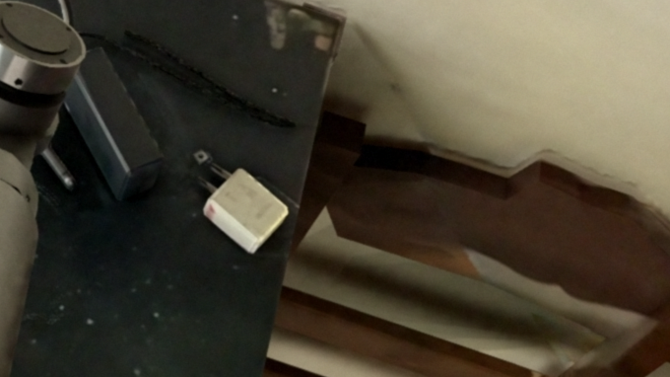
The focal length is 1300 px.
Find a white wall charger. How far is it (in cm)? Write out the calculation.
Location: (246, 207)
Endpoints: (217, 225), (257, 180)
Span in the image = √((257 - 217)² + (225 - 180)²) = 60 px
Real span ≈ 4.0 cm
Distance from the camera = focal length × real span / span in the image = 1300 × 4.0 / 60 = 86.7 cm
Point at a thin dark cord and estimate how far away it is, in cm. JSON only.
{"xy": [286, 121], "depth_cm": 91.2}
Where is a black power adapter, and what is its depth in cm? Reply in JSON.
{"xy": [120, 119], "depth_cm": 83.8}
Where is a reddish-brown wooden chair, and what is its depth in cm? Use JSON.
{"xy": [424, 207], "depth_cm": 110.1}
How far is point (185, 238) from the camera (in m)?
0.853
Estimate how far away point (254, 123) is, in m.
0.910
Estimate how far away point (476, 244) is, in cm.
112.6
